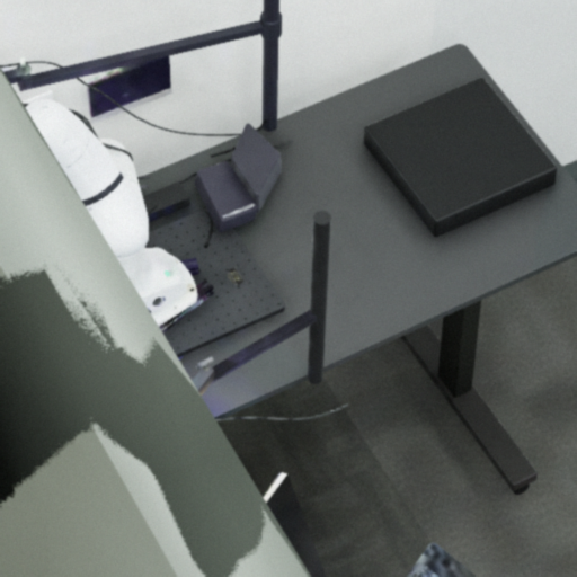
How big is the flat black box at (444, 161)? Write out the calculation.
Physical size ≈ 30.7 cm
Edges: (394, 184), (523, 127)
Apparent size = sqrt((523 - 394)^2 + (184 - 127)^2) = 141 px
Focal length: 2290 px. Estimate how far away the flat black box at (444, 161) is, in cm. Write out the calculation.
Distance from the camera = focal length * physical size / apparent size = 2290 * 30.7 / 141 = 498.6 cm
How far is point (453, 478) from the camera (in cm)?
552.0
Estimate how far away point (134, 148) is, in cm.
505.5
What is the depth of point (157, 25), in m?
4.79
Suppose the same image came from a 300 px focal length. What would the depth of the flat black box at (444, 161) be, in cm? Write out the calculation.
Distance from the camera = focal length * physical size / apparent size = 300 * 30.7 / 141 = 65.3 cm
